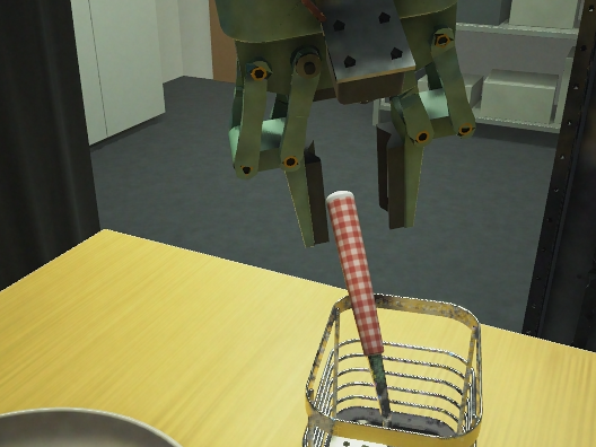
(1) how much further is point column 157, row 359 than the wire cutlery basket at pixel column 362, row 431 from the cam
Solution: 19.9 cm
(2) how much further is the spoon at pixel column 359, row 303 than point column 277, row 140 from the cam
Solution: 5.3 cm
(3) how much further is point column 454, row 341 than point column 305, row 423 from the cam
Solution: 7.6 cm
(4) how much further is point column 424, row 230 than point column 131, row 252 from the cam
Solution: 166.0 cm
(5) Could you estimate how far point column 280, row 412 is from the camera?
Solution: 41.7 cm
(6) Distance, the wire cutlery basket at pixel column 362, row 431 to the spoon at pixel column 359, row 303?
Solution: 8.4 cm
